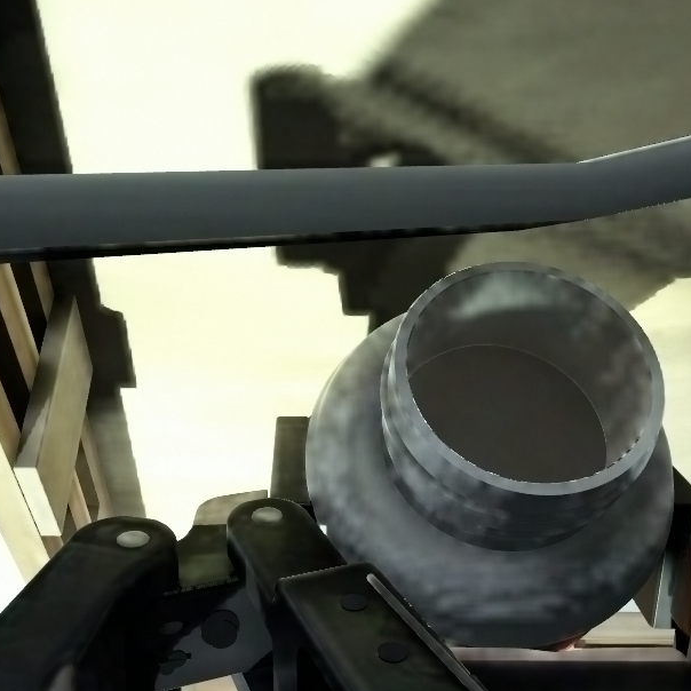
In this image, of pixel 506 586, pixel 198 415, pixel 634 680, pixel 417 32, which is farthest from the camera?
pixel 198 415

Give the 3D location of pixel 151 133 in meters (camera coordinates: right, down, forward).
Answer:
(-0.038, -0.042, 0.171)

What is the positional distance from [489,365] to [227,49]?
75 mm

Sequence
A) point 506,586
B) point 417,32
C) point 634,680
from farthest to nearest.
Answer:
1. point 417,32
2. point 506,586
3. point 634,680

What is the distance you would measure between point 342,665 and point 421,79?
0.11 m

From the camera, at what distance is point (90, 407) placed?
243mm

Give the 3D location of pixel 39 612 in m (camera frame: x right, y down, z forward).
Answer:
(-0.035, 0.030, 0.099)

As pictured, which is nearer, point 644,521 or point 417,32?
point 644,521

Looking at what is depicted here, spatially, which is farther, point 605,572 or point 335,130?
point 335,130

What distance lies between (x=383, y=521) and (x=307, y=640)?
3.1cm

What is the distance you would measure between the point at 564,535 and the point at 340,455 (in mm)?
33

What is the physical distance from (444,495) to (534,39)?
0.09m

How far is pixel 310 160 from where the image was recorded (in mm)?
178

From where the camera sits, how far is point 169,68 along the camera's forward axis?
0.16 m

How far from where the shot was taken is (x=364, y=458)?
12.6 cm

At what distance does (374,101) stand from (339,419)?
69mm

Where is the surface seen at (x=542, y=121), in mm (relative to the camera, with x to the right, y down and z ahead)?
(39, -44, 173)

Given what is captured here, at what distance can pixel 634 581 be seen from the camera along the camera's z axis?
0.12 meters

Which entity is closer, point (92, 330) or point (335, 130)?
point (335, 130)

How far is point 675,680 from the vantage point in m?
0.10

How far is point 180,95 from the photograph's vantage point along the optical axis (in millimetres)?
165

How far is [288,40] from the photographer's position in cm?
15.6

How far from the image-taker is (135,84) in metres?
0.16
